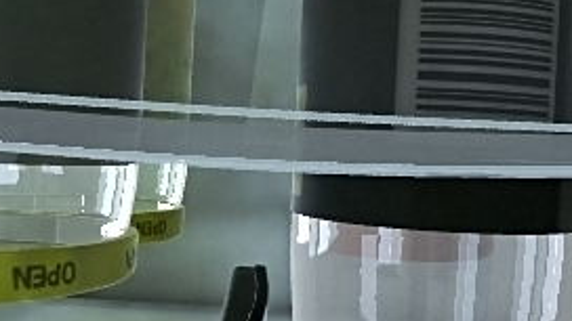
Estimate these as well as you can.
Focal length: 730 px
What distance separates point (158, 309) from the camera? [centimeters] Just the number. 33.3
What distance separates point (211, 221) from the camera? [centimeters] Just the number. 33.6
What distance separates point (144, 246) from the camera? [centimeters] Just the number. 33.9
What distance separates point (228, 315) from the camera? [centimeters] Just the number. 13.3
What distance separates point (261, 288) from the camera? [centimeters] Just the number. 14.2
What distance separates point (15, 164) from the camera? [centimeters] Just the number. 15.2
